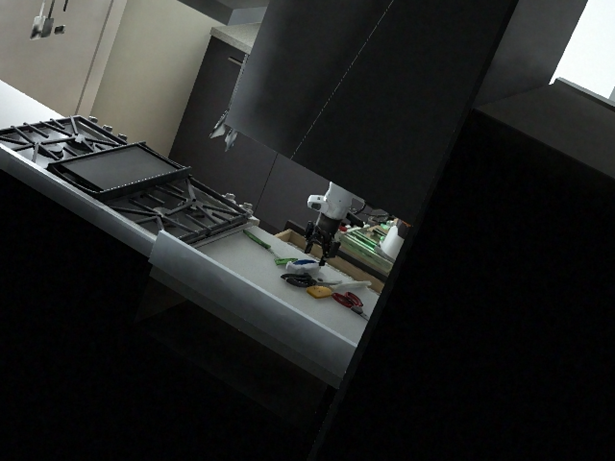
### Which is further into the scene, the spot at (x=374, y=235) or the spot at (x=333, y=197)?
spot at (x=374, y=235)

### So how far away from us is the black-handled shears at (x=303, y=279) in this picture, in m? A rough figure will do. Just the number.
4.0

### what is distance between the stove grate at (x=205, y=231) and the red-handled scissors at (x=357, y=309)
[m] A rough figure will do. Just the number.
0.5

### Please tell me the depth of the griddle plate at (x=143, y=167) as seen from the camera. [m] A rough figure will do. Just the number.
4.2

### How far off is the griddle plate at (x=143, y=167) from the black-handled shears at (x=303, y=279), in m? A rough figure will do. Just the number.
0.7

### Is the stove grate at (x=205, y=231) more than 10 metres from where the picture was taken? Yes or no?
no

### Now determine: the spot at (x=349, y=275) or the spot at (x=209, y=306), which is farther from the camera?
spot at (x=349, y=275)

